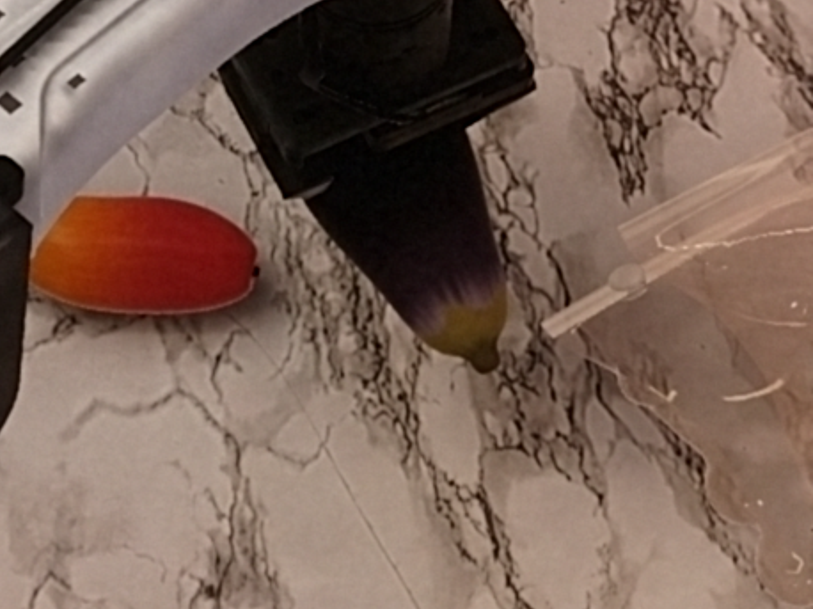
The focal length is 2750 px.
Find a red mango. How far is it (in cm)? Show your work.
Location: (197, 276)
Edges: (142, 312), (147, 195)
Span in the image = √((147 - 142)² + (312 - 195)²) = 117 px
Real span ≈ 5.1 cm
Depth = focal length × real span / span in the image = 2750 × 5.1 / 117 = 119.9 cm
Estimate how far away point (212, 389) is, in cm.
119.5
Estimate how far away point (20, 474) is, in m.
1.169
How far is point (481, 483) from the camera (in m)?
1.177
